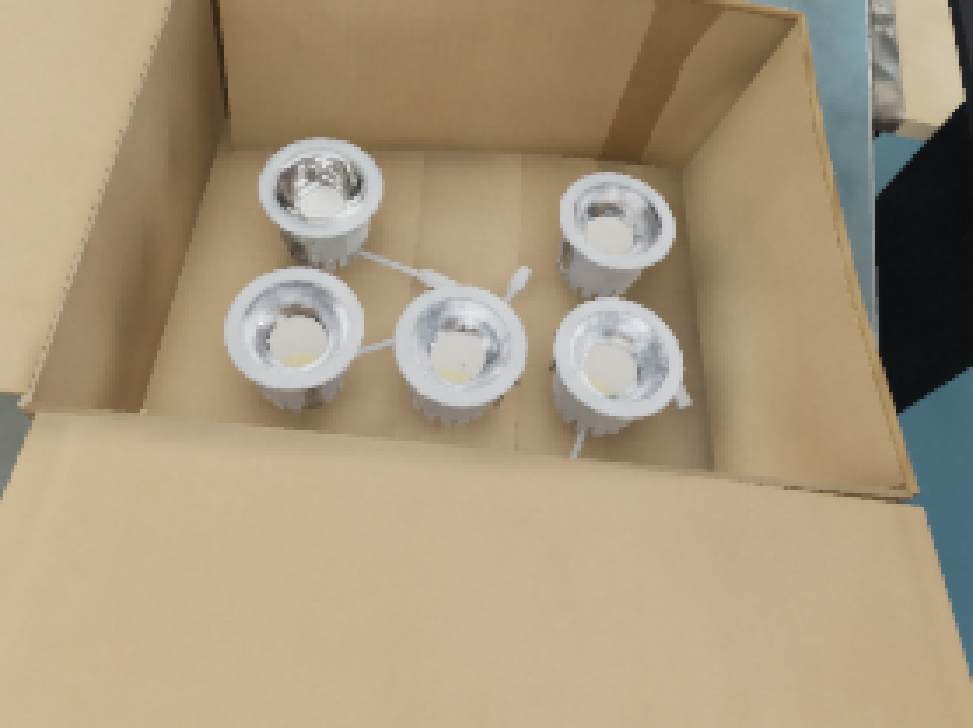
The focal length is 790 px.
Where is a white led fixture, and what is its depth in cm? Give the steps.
Location: (617, 243)
Edges: (563, 276), (650, 189)
Apparent span = √((650 − 563)² + (276 − 189)²) = 123 px
Real span ≈ 7.1 cm
Distance from the camera = focal length × real span / apparent span = 790 × 7.1 / 123 = 45.6 cm
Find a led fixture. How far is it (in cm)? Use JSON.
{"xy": [313, 218], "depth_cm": 43.3}
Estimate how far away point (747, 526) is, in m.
0.278
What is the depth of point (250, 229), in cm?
46.4
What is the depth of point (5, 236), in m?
0.287
